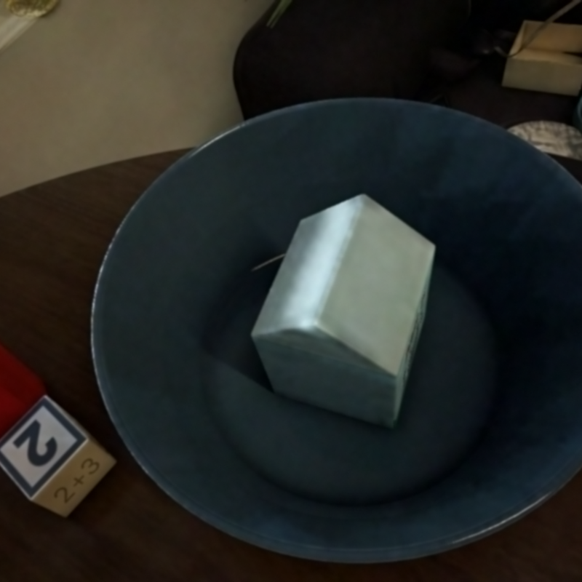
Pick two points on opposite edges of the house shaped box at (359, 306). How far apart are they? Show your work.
Physical span ~ 5.7 cm
Edge pixels: (274, 280), (422, 325)
Apparent span = sqrt((422 - 274)**2 + (325 - 280)**2) = 155 px
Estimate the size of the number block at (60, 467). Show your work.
Physical span ~ 4.1 cm
Edge pixels: (16, 424), (87, 493)
Apparent span = sqrt((87 - 16)**2 + (493 - 424)**2) = 99 px
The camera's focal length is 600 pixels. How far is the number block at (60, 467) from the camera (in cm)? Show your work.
Depth = focal length * physical span / apparent span = 600 * 4.1 / 99 = 24.8 cm
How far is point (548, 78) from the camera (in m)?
1.126
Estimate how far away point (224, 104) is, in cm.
124.3
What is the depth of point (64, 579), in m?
0.232
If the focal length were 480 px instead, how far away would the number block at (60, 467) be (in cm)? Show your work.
Depth = focal length * physical span / apparent span = 480 * 4.1 / 99 = 19.9 cm
